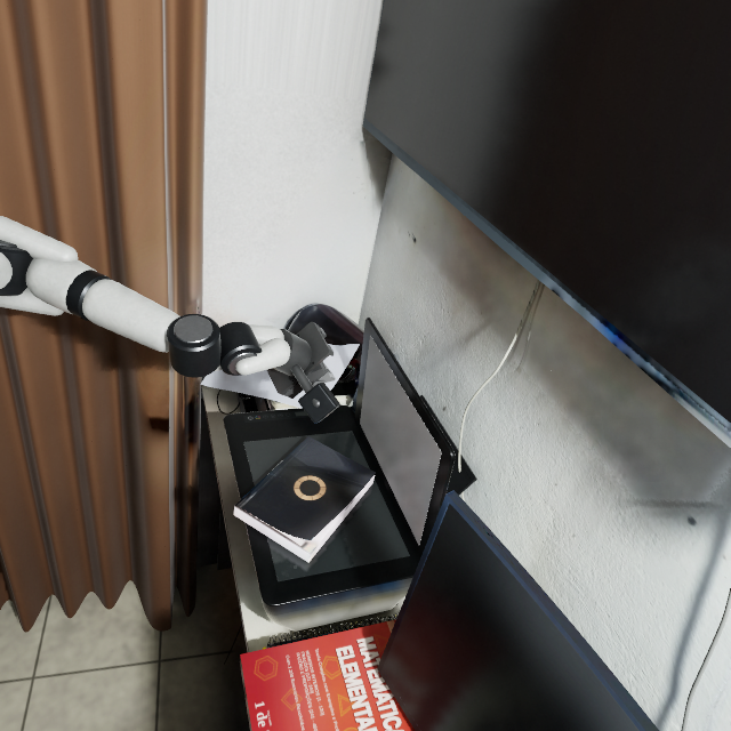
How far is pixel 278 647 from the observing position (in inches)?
33.03

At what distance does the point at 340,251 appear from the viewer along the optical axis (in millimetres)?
1380

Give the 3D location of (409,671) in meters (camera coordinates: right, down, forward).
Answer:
(0.057, 0.396, 0.746)

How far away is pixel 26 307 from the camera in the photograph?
75.6 cm

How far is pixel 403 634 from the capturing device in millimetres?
740

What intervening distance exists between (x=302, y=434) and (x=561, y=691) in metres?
0.712

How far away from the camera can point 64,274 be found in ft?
2.395

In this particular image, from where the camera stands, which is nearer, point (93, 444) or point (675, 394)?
point (675, 394)

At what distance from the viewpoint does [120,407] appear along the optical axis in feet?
4.584

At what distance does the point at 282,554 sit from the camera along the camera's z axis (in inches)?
35.79

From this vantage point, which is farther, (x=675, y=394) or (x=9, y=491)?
(x=9, y=491)

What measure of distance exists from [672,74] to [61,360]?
1228 millimetres

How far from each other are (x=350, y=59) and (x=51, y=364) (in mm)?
896

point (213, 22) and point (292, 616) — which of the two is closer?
point (292, 616)

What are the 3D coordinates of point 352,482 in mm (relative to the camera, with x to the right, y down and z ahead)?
(-23, 209, 1027)

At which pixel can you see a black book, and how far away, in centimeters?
(318,508), 96.2 centimeters

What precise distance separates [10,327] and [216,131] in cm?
55.0

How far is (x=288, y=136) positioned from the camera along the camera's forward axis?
3.875ft
